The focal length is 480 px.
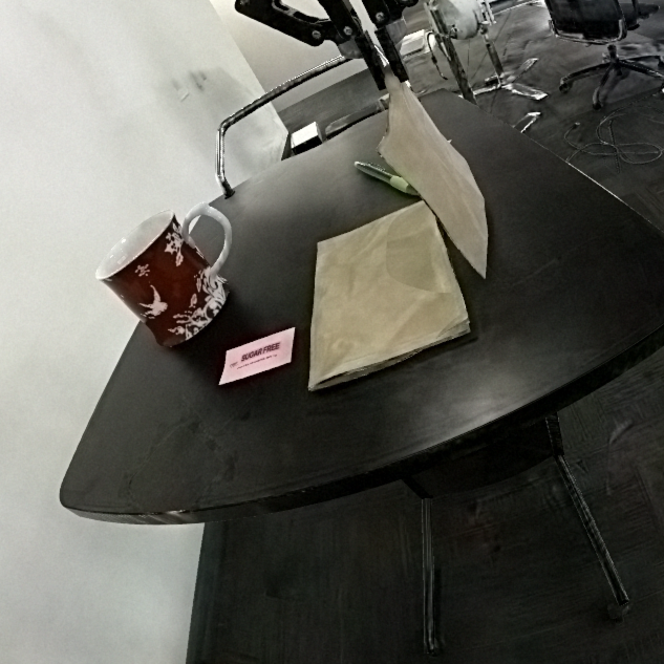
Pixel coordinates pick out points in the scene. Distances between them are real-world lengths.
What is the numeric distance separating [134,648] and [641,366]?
1561mm

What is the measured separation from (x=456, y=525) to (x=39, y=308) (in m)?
1.235

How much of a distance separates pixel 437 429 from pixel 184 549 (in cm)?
131.6

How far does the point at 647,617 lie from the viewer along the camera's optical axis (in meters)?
0.768

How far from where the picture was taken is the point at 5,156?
110.7cm

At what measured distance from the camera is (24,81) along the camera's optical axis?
122.3 centimetres

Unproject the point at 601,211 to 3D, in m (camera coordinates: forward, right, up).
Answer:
(0.278, 0.178, 0.078)

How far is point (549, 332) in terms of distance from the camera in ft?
0.787

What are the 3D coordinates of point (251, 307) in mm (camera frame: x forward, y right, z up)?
(410, -69, 20)

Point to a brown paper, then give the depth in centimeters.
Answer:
(406,155), 24.9 centimeters

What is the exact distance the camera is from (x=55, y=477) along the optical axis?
991mm

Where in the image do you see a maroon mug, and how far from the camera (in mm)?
(170, 288), 398 mm

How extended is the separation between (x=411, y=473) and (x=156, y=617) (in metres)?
1.201

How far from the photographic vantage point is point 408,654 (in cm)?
98.6

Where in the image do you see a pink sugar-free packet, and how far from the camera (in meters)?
(282, 341), 0.350 meters

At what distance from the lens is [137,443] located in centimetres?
35.7

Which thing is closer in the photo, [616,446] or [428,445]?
[428,445]

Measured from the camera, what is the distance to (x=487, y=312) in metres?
0.273

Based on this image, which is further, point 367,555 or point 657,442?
point 367,555

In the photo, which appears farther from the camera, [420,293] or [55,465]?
[55,465]
